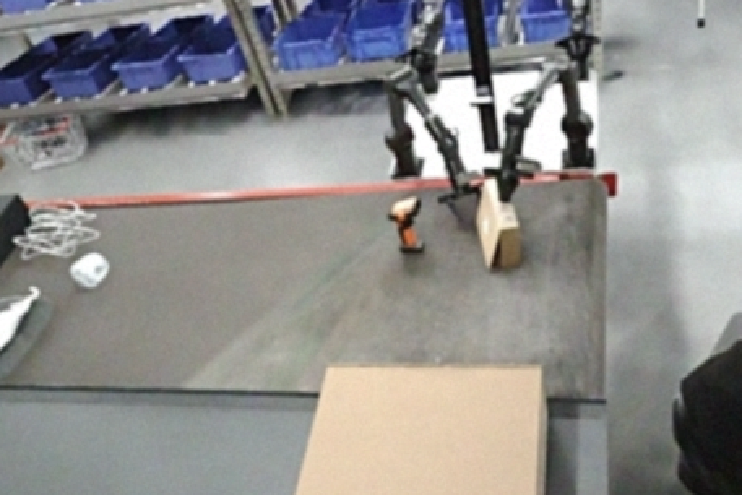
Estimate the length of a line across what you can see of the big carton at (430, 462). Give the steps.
Real size: about 49.0 cm
Edge pixels: (304, 458), (545, 467)
Size in the image = sqrt((545 - 304)^2 + (467 - 458)^2) = 241 px
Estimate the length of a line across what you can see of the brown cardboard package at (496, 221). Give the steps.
Real size: about 26.9 cm
Edge pixels: (486, 180), (508, 267)
Size in the image = sqrt((508 - 486)^2 + (267 - 180)^2) = 90 px
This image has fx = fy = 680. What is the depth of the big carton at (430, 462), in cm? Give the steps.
Depth = focal length * real size / size in the image = 680 * 49.0 / 241 = 138.3 cm
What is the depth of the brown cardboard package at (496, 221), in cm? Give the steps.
Depth = focal length * real size / size in the image = 680 * 26.9 / 90 = 203.2 cm
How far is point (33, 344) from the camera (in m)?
2.10
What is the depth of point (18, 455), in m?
1.78
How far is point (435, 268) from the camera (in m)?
2.01
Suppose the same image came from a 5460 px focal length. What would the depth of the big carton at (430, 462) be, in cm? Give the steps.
Depth = focal length * real size / size in the image = 5460 * 49.0 / 241 = 1110.1 cm
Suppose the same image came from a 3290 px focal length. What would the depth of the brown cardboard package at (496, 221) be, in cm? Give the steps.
Depth = focal length * real size / size in the image = 3290 * 26.9 / 90 = 983.3 cm
